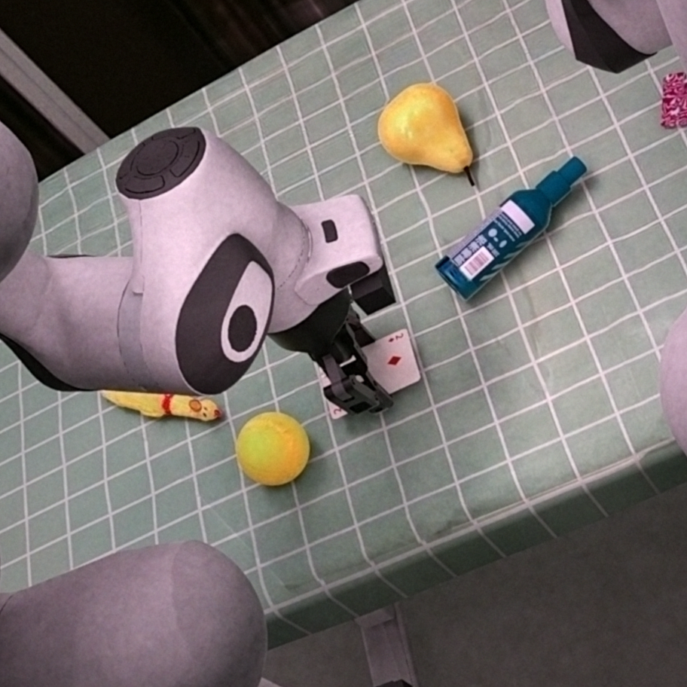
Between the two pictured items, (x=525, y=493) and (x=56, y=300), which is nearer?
(x=56, y=300)

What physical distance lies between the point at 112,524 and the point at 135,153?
452 mm

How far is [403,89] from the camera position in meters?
1.346

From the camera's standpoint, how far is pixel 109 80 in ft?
5.554

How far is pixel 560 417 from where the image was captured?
109.7 centimetres

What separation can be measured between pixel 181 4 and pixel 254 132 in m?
0.261

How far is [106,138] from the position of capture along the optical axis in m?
1.779

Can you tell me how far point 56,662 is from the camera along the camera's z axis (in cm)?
70.8

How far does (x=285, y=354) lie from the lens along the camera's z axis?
1258 millimetres

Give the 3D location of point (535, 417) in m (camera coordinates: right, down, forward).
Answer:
(0.158, 0.061, 1.107)

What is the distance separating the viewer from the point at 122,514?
1.257 m

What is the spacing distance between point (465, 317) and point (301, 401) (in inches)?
6.59

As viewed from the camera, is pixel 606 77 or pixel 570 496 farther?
pixel 606 77

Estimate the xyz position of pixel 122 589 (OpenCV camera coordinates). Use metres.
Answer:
(-0.116, 0.129, 0.712)

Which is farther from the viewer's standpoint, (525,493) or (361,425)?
(361,425)

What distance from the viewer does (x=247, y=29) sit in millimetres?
1619

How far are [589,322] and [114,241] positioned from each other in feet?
1.809
